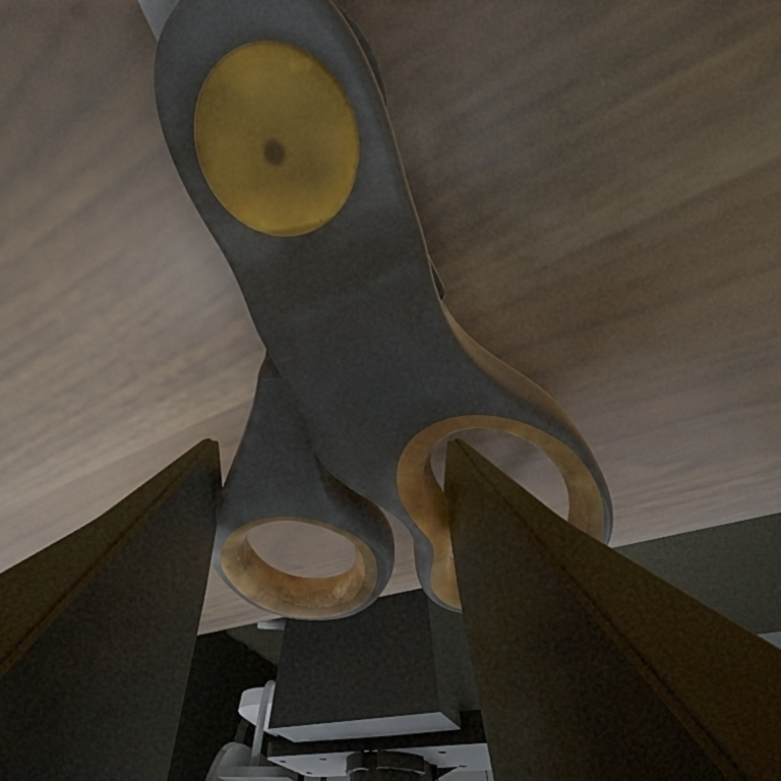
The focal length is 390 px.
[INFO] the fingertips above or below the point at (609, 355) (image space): below
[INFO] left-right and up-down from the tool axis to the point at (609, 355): right by 0.063 metres, then up by 0.019 metres
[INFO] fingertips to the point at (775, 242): 0.094 metres
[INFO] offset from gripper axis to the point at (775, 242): right by 0.084 metres, then up by 0.043 metres
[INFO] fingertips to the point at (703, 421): 0.097 metres
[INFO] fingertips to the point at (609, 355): 0.069 metres
